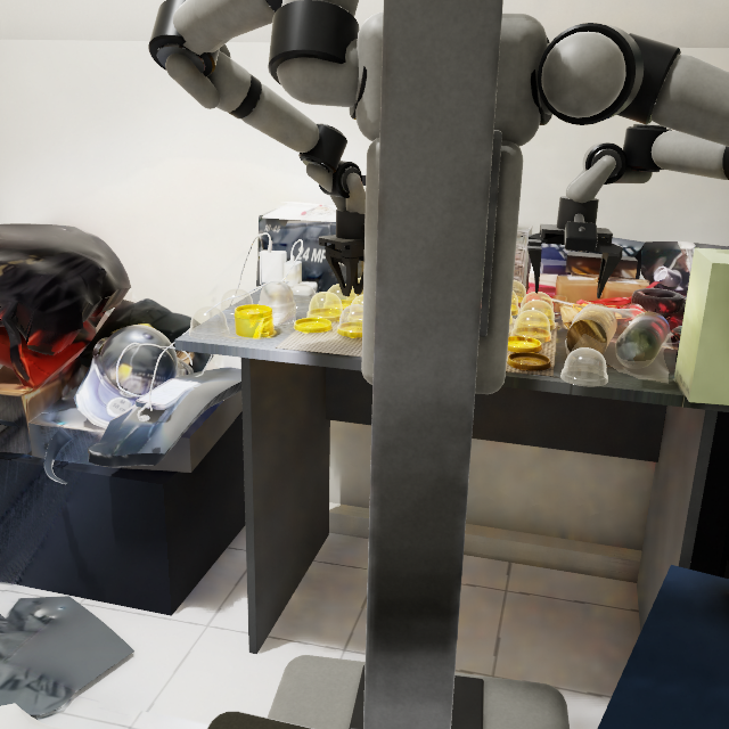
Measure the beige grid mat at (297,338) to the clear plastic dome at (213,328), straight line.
About 0.5 ft apart.
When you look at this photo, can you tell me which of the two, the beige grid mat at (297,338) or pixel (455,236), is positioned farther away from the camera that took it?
I'd go with the beige grid mat at (297,338).
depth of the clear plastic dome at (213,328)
Close to 4.5 ft.
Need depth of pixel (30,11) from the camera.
It's 6.3 ft away.
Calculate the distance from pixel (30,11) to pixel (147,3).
Roughly 1.0 ft in a straight line.
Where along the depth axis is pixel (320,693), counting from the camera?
Somewhere near 4.2 ft.
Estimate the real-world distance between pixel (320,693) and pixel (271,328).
2.0 ft
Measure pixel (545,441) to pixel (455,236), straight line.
The distance is about 3.8 ft.
